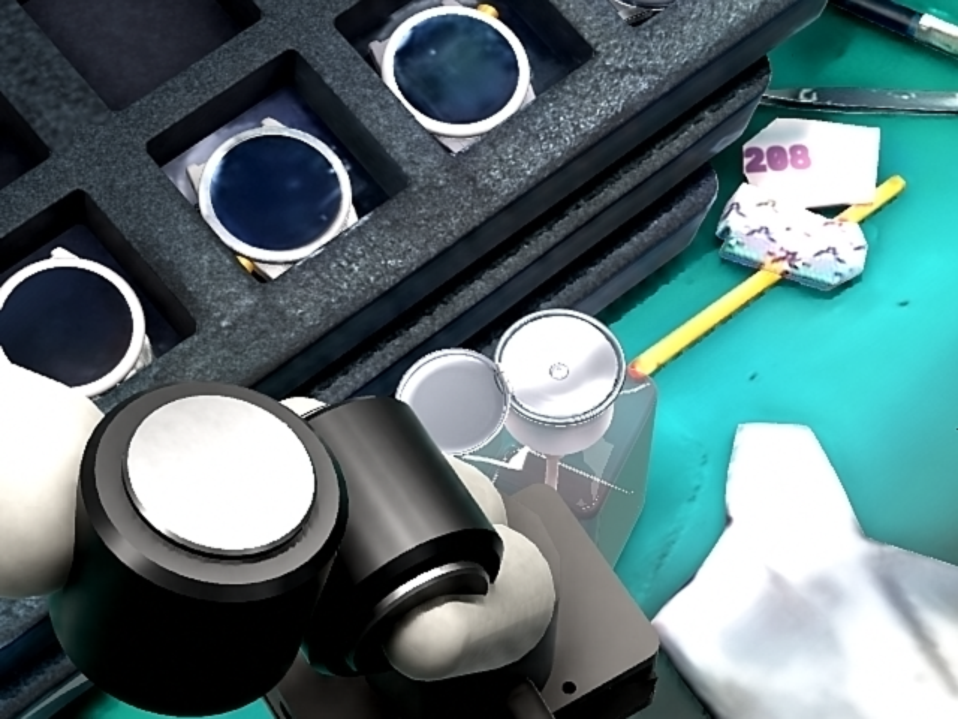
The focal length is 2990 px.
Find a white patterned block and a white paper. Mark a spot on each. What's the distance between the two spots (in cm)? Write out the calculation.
White patterned block: at (767, 243), depth ≈ 111.4 cm
White paper: at (809, 153), depth ≈ 114.8 cm
Offset in the image plane ≈ 4.1 cm
Depth offset = 114.8 − 111.4 = 3.4 cm
Distance = √(offset in the image plane² + depth offset²) = √(4.1² + 3.4²) = 5.3 cm
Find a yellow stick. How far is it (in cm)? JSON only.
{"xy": [759, 280], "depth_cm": 111.4}
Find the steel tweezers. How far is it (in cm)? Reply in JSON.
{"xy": [883, 96], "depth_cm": 115.8}
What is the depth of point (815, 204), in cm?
113.3
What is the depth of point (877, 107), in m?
1.155
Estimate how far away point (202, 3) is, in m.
1.044
